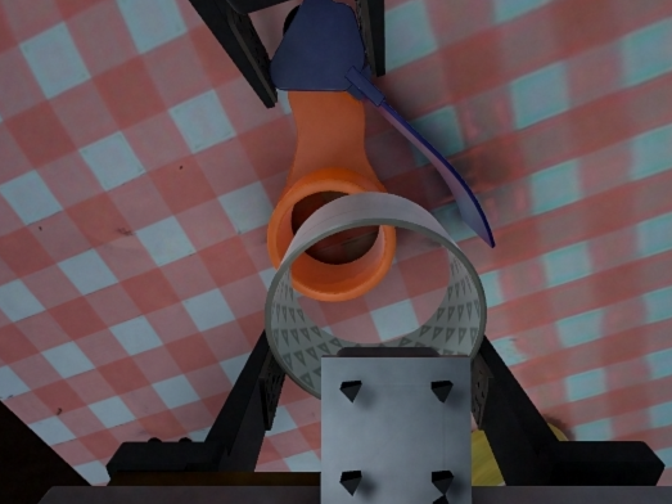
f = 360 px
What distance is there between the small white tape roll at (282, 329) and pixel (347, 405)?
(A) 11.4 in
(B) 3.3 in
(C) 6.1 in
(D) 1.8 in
B
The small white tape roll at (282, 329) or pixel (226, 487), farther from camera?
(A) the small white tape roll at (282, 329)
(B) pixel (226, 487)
A
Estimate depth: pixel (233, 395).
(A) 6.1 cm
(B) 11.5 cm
B
